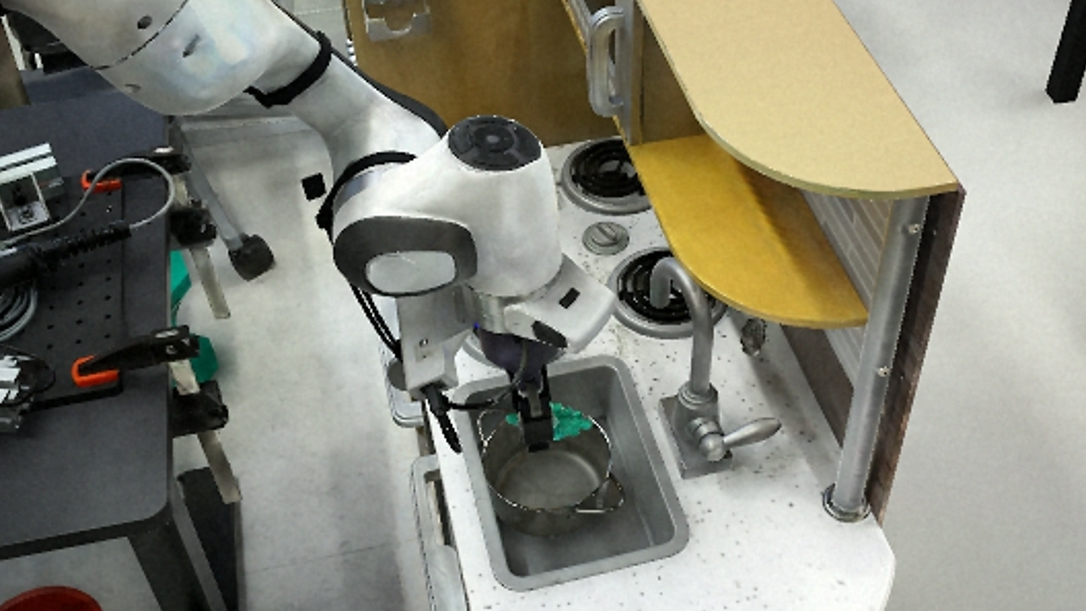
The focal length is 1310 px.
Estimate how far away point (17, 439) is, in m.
1.116
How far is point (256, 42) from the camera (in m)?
0.881
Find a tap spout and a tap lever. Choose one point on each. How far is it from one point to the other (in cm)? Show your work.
Tap spout: pixel (700, 379), depth ≈ 121.5 cm
Tap lever: pixel (755, 430), depth ≈ 122.2 cm
Difference across the image ≈ 7.2 cm
Depth difference = 122.2 - 121.5 = 0.7 cm
Straight-line distance = √(difference across the image² + depth difference²) = √(7.2² + 0.7²) = 7.2 cm
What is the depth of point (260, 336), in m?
2.158
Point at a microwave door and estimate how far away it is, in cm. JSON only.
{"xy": [613, 38], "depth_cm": 124.2}
